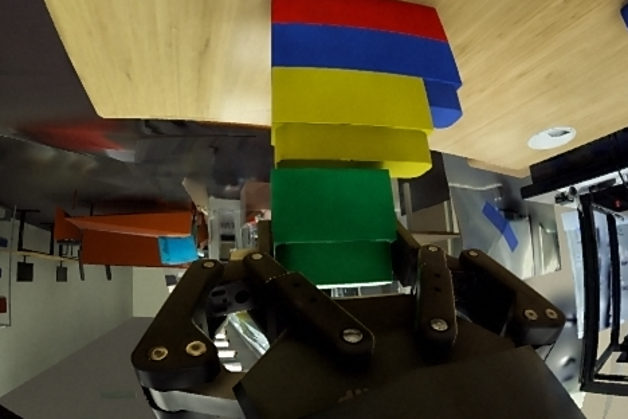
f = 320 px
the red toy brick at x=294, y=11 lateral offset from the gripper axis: left by 1.5 cm
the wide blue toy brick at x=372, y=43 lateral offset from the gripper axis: right by 3.4 cm
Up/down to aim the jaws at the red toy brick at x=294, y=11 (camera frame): up
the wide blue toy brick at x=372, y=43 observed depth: 17.5 cm
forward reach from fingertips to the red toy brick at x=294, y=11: 5.8 cm
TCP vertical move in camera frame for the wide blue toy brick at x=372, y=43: up
